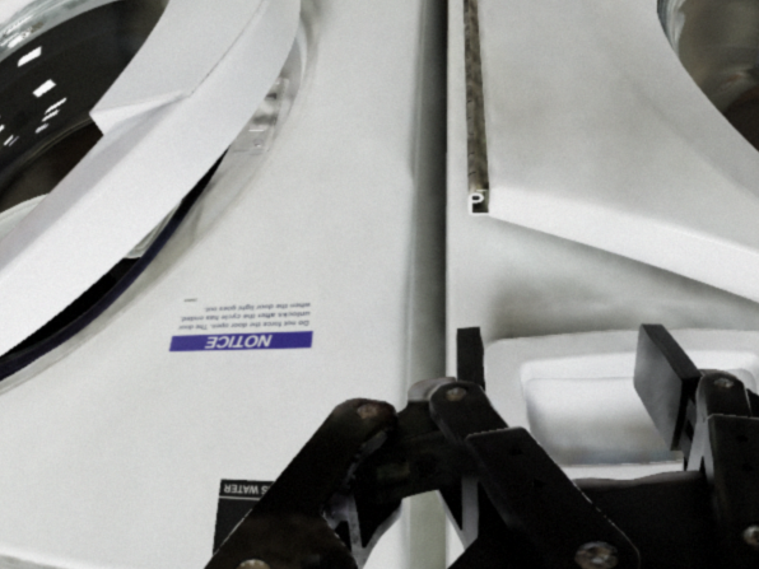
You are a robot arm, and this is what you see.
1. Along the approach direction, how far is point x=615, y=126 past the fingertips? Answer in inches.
4.7 inches
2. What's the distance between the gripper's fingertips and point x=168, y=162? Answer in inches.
7.9 inches
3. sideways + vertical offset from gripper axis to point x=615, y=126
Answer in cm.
4.8 centimetres right / 6.1 centimetres up
